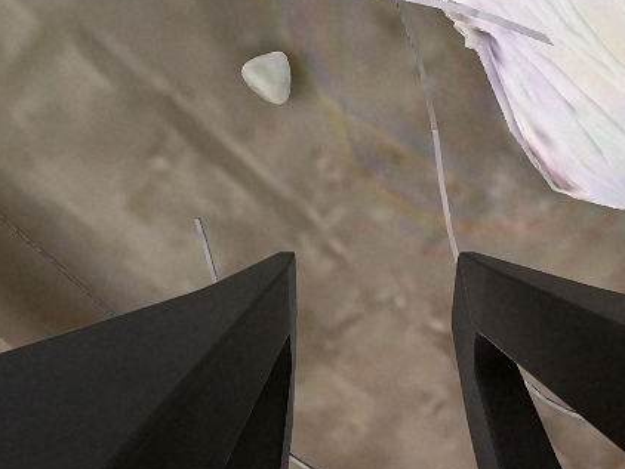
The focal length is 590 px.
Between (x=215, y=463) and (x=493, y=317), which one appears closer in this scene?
(x=215, y=463)

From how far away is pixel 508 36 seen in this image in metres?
0.08

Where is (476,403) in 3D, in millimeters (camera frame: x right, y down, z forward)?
(23, 24, 83)

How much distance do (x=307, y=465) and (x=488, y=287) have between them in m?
0.10

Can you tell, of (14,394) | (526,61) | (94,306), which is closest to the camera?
(14,394)

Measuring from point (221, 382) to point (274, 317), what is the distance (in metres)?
0.03

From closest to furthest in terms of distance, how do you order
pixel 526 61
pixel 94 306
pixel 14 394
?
pixel 14 394
pixel 526 61
pixel 94 306

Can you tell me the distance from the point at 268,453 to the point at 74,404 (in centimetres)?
5.0

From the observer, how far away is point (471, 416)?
0.280 ft

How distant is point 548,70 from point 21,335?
120mm

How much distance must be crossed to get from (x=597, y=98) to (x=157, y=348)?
0.232 feet

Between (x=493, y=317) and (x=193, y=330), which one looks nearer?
(x=193, y=330)

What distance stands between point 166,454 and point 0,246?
12.0 centimetres

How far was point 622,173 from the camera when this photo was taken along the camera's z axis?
8.9cm

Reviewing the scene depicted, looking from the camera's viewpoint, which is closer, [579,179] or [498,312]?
[498,312]

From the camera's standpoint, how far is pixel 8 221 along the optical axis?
0.13 m

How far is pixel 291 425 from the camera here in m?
0.09

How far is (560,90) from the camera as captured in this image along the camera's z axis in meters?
0.08

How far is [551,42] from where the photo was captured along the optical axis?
80 mm

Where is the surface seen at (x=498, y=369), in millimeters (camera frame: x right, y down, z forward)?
(26, 19, 83)

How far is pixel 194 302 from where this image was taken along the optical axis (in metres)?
0.05

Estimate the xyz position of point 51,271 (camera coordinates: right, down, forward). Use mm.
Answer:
(-59, 8, 135)

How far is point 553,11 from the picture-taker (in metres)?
0.08
